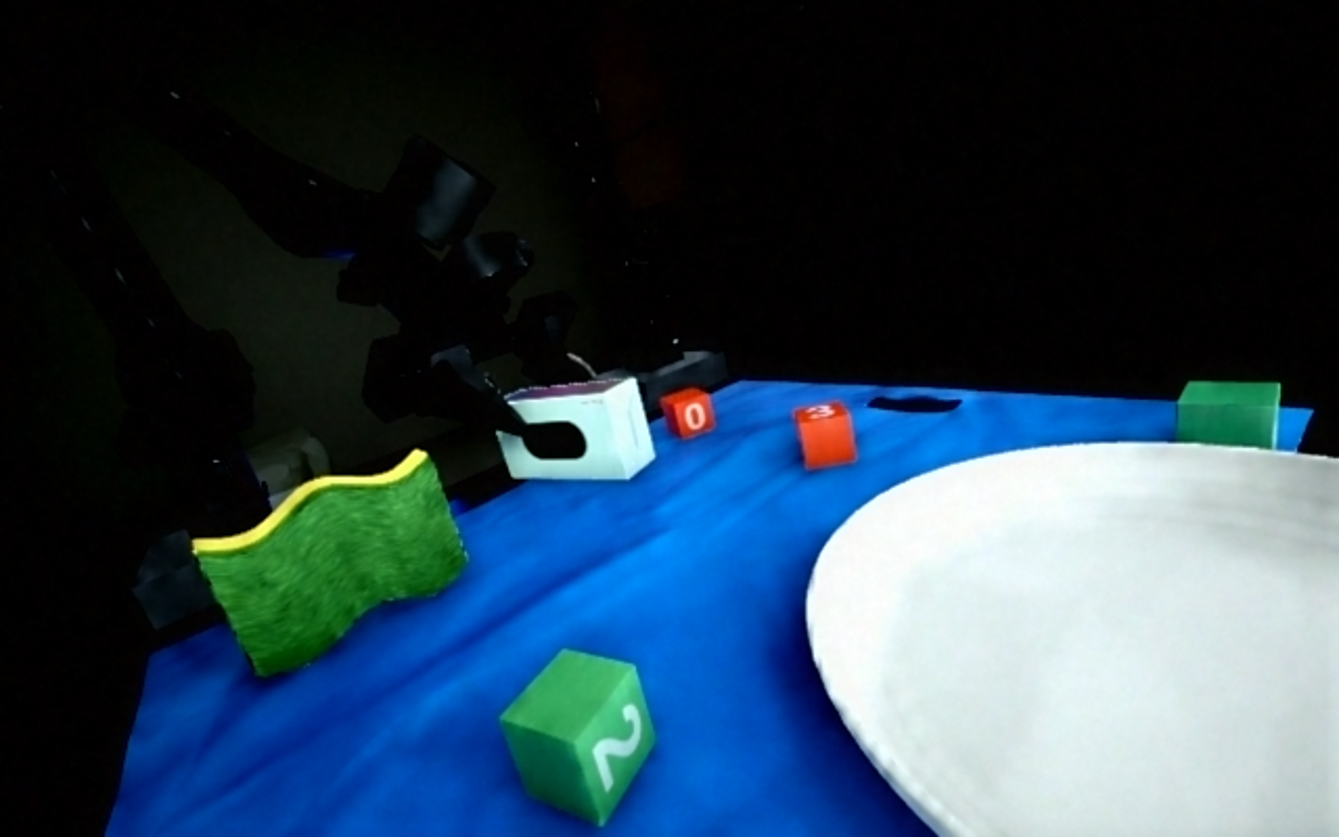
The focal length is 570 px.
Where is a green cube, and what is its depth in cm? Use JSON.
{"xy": [582, 731], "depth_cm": 15.1}
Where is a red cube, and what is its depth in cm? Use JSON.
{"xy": [676, 411], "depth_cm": 44.3}
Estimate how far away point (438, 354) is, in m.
0.38
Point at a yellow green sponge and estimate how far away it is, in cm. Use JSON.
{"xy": [360, 551], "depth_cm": 27.7}
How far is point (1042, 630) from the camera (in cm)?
18.1
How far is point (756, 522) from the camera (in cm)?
29.9
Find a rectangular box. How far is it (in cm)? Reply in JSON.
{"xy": [614, 417], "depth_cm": 38.5}
